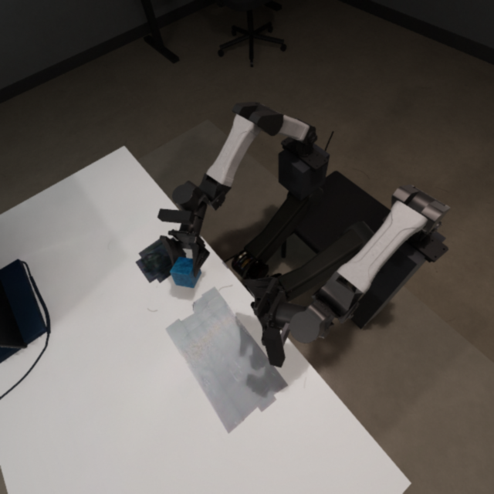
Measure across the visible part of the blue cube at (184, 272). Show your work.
Actual span ≈ 7.9 cm
Endpoints: (173, 266), (198, 279)
Apparent span = √((198 − 173)² + (279 − 266)²) = 28 px
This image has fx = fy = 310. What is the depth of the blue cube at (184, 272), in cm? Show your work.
Distance from the camera = focal length × actual span ÷ apparent span = 310 × 7.9 ÷ 28 = 87.5 cm
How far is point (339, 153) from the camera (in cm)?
220.3
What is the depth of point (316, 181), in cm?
127.0
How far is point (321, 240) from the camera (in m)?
1.357
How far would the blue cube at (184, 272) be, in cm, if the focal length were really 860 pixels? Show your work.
Distance from the camera = focal length × actual span ÷ apparent span = 860 × 7.9 ÷ 28 = 242.6 cm
